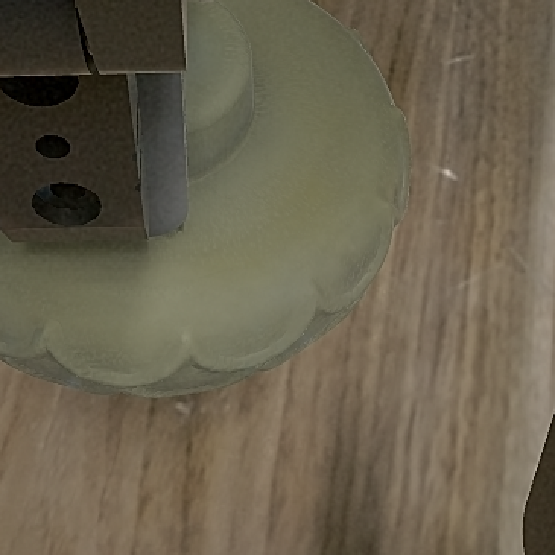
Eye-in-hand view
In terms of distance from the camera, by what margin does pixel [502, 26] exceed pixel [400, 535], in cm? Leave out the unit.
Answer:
8.1
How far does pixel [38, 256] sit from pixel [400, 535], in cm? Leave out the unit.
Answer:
11.4
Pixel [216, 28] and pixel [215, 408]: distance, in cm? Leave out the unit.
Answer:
10.6
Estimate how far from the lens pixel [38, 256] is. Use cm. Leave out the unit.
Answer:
9.7
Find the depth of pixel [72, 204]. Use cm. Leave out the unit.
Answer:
8.5
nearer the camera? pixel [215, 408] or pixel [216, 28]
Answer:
pixel [216, 28]
